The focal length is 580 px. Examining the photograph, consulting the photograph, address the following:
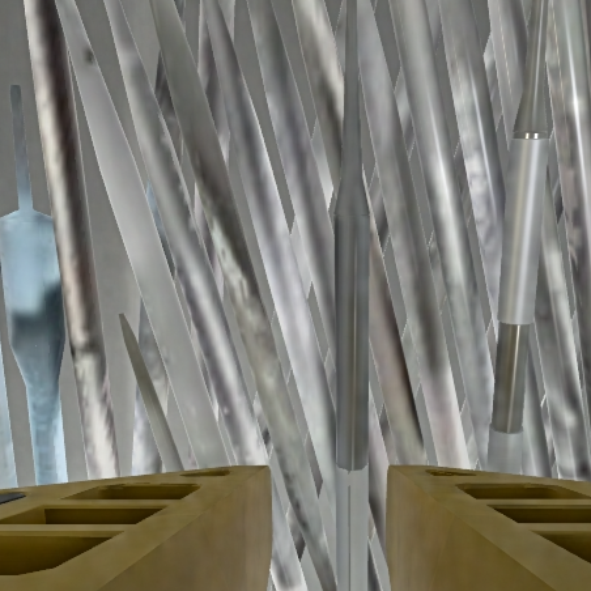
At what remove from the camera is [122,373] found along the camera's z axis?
0.357 feet

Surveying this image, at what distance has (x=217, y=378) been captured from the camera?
0.316ft

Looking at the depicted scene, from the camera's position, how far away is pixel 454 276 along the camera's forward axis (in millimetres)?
90

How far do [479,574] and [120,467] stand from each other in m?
0.089

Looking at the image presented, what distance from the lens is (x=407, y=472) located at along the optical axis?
2.83 inches

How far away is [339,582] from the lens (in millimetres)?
99

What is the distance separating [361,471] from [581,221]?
52mm

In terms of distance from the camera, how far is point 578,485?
6.0cm

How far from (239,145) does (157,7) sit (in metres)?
0.022

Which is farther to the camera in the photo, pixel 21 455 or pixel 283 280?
pixel 21 455

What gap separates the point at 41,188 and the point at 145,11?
0.034 m

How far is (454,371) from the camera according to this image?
0.104 m

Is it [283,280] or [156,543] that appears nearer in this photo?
[156,543]

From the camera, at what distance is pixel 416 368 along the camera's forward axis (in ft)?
0.325

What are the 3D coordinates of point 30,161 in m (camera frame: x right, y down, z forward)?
(-0.044, -0.022, 0.101)

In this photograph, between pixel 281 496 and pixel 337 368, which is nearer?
pixel 337 368

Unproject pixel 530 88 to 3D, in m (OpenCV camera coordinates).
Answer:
(0.032, -0.029, 0.079)
